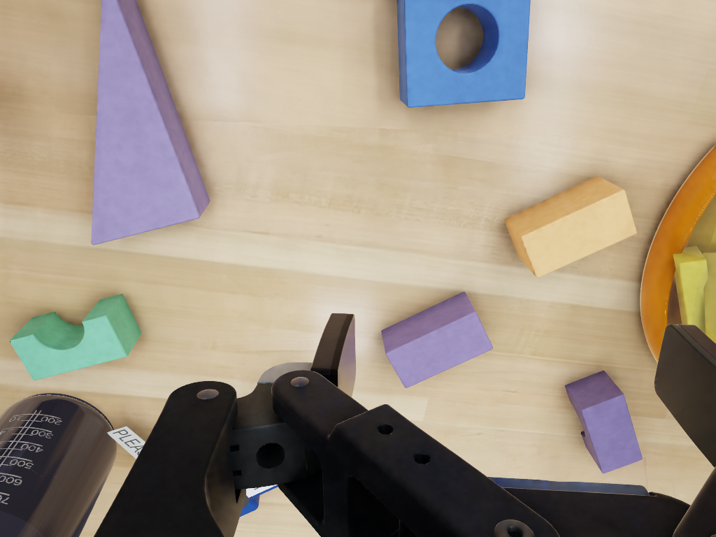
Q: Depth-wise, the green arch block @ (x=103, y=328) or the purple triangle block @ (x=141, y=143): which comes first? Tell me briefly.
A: That's the purple triangle block.
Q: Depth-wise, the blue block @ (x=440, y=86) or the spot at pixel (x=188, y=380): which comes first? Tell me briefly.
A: That's the blue block @ (x=440, y=86).
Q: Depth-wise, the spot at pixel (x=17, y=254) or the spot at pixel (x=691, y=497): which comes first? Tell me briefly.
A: That's the spot at pixel (x=17, y=254).
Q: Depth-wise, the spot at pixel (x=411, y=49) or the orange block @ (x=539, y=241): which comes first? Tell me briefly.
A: That's the spot at pixel (x=411, y=49).
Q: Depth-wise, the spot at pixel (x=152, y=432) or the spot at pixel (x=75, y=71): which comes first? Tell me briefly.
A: That's the spot at pixel (x=152, y=432).
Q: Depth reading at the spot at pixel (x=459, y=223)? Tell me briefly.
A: 413 mm or so.
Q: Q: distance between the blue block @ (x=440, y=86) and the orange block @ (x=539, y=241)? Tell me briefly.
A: approx 127 mm
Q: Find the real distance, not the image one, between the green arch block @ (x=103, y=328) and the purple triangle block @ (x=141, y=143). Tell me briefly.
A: It comes to 139 mm.
